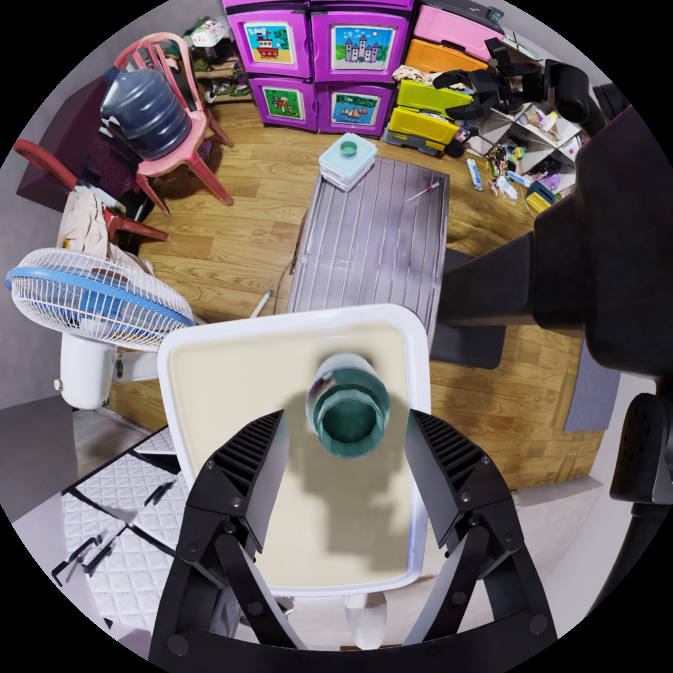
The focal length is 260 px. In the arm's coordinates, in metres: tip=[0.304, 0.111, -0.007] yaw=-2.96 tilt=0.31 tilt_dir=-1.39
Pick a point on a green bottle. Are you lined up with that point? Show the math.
Green bottle: pixel (353, 424)
Where the gripper would land: (346, 417)
Error right in the picture ≈ 0.003 m
Error up in the picture ≈ -0.004 m
Picture right, in the arm's axes = (cos(yaw), sin(yaw)) = (cos(-2.96), sin(-2.96)) = (-0.984, -0.181)
Picture up, in the arm's axes = (-sin(yaw), cos(yaw)) = (0.181, -0.984)
Move = error right × picture right + error up × picture up = 0.003 × (-0.984, -0.181) + (-0.004) × (0.181, -0.984) = (-0.004, 0.003) m
New position = tip + move = (0.304, 0.111) + (-0.004, 0.003) = (0.300, 0.114) m
Length of the move = √((-0.004)² + 0.003²) = 0.005 m
Lined up (within 0.02 m)? 0.005 < 0.02, so yes
